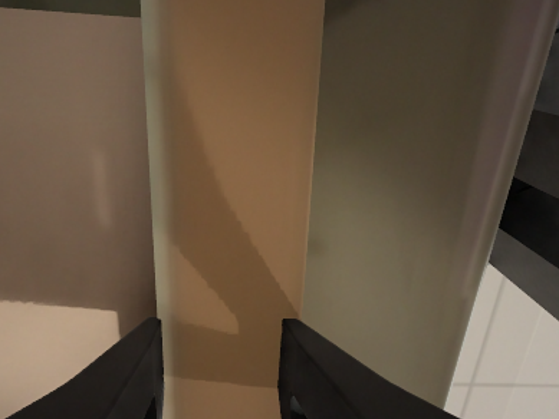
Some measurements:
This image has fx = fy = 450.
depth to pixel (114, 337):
10 cm
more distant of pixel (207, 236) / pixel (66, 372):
pixel (66, 372)
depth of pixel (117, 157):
8 cm
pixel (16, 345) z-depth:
10 cm
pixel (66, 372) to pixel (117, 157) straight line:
5 cm
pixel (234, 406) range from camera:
9 cm
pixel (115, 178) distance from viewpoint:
9 cm
